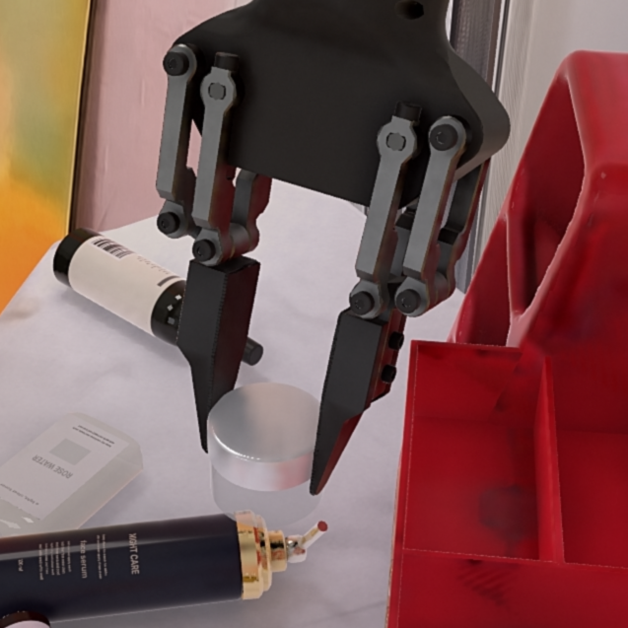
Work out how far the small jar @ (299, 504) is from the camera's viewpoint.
363 millimeters

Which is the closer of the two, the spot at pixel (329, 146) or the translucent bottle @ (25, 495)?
the spot at pixel (329, 146)

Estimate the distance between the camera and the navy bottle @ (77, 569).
567 millimeters

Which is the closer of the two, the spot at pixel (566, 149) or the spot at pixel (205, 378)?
the spot at pixel (205, 378)

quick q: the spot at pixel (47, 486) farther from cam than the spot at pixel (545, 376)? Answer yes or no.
yes

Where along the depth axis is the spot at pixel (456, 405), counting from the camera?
484 millimeters

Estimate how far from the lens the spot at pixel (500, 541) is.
435 millimeters

